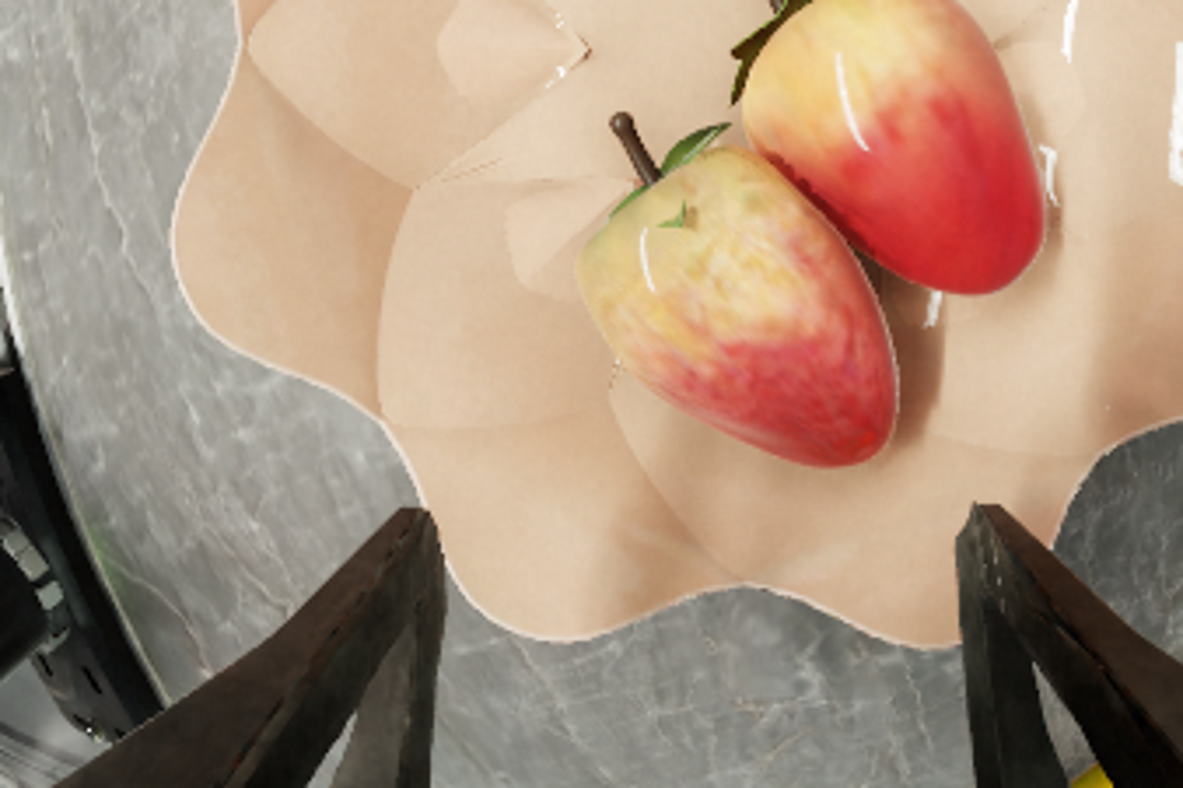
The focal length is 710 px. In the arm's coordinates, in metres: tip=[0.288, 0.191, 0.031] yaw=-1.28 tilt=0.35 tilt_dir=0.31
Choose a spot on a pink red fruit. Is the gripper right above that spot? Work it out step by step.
Pink red fruit: pixel (680, 260)
Going straight down, the gripper lands at: (701, 422)
Gap right in the image: about -0.004 m
Gap up in the image: about 0.039 m
Image right, in the arm's axes = (cos(yaw), sin(yaw)) = (cos(-1.28), sin(-1.28)) = (0.287, -0.958)
Image up, in the arm's axes = (-sin(yaw), cos(yaw)) = (0.958, 0.287)
Move = gap right * image right + gap up * image up = -0.004 * (0.287, -0.958) + 0.039 * (0.958, 0.287) = (0.036, 0.015) m
Goal = tip + move = (0.288, 0.191) + (0.036, 0.015) = (0.324, 0.206) m
Distance to move = sqrt(0.036^2 + 0.015^2) = 0.039 m
Lined up (within 0.02 m)? 0.039 >= 0.02, so no
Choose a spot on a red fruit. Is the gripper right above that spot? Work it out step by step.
Red fruit: pixel (873, 138)
Going straight down, the gripper lands at: (701, 422)
Gap right in the image: about 0.030 m
Gap up in the image: about 0.060 m
Image right, in the arm's axes = (cos(yaw), sin(yaw)) = (cos(-1.28), sin(-1.28)) = (0.287, -0.958)
Image up, in the arm's axes = (-sin(yaw), cos(yaw)) = (0.958, 0.287)
Move = gap right * image right + gap up * image up = 0.030 * (0.287, -0.958) + 0.060 * (0.958, 0.287) = (0.066, -0.012) m
Goal = tip + move = (0.288, 0.191) + (0.066, -0.012) = (0.354, 0.179) m
Distance to move = sqrt(0.066^2 + (-0.012)^2) = 0.067 m
Lined up (within 0.02 m)? 0.067 >= 0.02, so no
